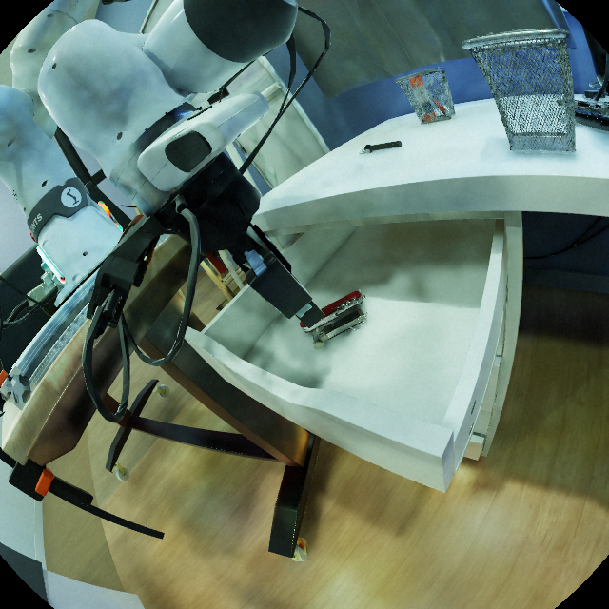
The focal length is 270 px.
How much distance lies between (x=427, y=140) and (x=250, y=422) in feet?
1.940

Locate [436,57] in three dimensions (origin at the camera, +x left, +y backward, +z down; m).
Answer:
(-0.349, -0.444, -0.653)

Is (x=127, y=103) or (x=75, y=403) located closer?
(x=127, y=103)

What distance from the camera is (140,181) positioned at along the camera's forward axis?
147mm

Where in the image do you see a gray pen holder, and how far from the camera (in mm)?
(469,45), 114 mm

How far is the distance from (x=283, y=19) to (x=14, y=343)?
2.360 feet

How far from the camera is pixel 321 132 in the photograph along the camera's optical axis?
98.0 centimetres

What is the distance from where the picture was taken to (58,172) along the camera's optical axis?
0.253 m

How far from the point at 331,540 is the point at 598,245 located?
1.303m

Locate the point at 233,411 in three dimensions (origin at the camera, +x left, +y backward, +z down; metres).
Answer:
(0.135, -0.478, 0.204)

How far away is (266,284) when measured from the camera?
0.190 metres

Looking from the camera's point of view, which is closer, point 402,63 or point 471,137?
point 471,137

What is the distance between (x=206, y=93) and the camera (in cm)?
18.4

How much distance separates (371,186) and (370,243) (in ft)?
0.740

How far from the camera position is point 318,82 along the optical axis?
2.186 ft

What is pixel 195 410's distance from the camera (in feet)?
4.092

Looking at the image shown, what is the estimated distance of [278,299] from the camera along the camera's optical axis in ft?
0.670

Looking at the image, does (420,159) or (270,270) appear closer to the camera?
(270,270)
